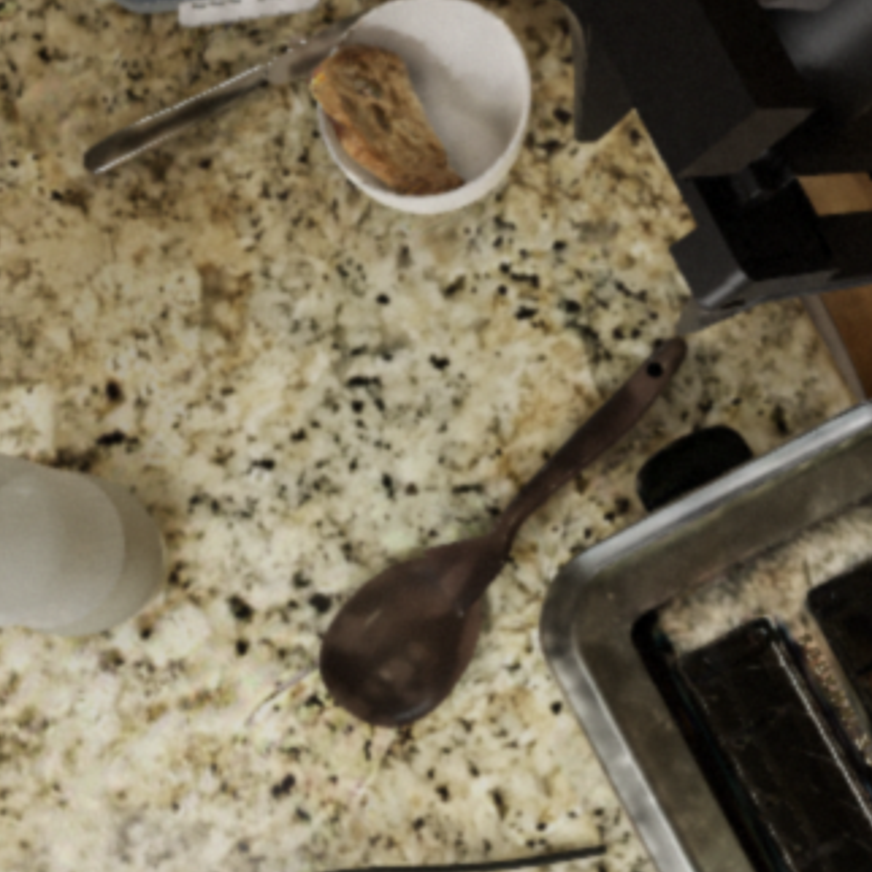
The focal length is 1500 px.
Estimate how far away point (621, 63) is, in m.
0.338
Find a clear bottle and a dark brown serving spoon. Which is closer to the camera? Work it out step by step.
Clear bottle: pixel (6, 542), depth ≈ 59.7 cm
Dark brown serving spoon: pixel (429, 607), depth ≈ 77.4 cm
Depths: 59.7 < 77.4
Closer: clear bottle
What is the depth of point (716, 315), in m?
0.491
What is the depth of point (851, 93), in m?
0.393
